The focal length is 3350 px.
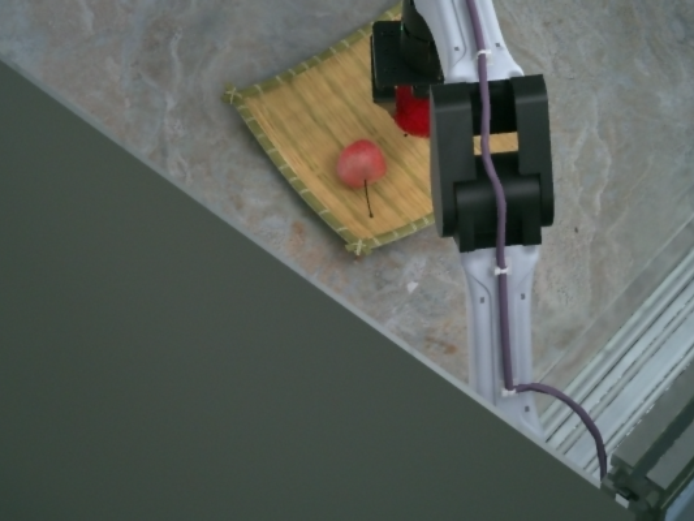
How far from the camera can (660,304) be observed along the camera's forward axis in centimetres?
300.4

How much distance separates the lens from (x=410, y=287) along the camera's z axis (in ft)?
9.827

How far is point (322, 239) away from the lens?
302.0 centimetres

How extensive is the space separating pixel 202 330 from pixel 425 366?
8.69 inches

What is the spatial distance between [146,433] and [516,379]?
0.521 m

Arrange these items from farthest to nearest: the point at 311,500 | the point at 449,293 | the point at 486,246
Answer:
1. the point at 449,293
2. the point at 486,246
3. the point at 311,500

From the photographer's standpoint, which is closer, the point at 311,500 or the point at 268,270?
the point at 268,270

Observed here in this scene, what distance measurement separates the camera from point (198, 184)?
304.7 cm

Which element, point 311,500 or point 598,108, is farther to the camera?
point 598,108

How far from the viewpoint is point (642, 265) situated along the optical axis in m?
3.012

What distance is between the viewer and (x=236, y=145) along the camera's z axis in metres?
3.070

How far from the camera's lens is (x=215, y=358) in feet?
6.801

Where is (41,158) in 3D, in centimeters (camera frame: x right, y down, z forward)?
(-18.6, -6.2, 203.9)

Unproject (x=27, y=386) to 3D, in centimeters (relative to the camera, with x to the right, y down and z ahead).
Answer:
(-22.2, 8.7, 233.1)

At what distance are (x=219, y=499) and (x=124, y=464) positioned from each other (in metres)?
0.103

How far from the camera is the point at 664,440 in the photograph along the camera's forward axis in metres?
1.832

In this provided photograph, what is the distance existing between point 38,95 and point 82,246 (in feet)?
0.478
